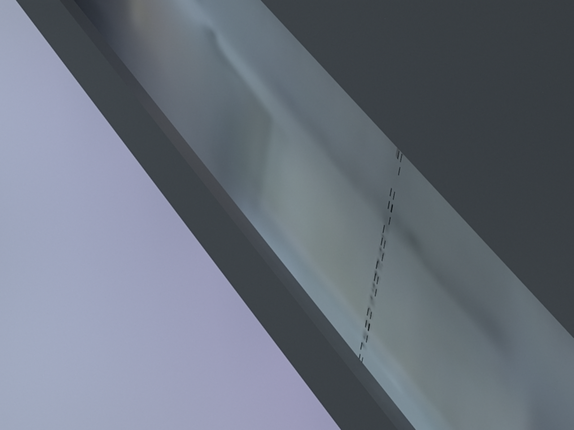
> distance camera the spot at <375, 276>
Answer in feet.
12.4
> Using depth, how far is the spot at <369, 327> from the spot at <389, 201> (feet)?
0.8
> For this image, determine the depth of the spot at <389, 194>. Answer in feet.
12.1
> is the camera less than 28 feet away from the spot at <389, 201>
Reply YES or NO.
YES
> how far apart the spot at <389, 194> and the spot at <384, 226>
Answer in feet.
0.2
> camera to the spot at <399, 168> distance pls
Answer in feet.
12.0
